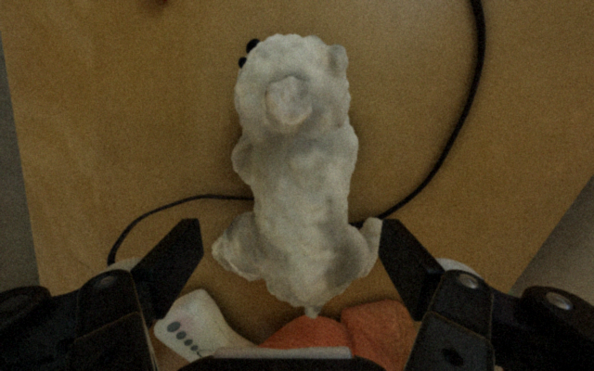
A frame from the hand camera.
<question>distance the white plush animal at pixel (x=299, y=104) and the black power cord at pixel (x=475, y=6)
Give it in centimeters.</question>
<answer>16.0 centimeters</answer>
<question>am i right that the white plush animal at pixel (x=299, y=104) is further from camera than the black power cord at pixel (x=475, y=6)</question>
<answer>no</answer>
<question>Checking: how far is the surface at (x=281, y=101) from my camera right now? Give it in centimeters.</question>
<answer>8.8 centimeters</answer>
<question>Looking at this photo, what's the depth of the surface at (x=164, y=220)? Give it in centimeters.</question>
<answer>21.2 centimeters</answer>
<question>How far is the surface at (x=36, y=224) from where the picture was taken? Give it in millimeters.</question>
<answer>216 millimeters</answer>
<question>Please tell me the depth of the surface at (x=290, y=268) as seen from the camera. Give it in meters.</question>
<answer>0.128 meters</answer>
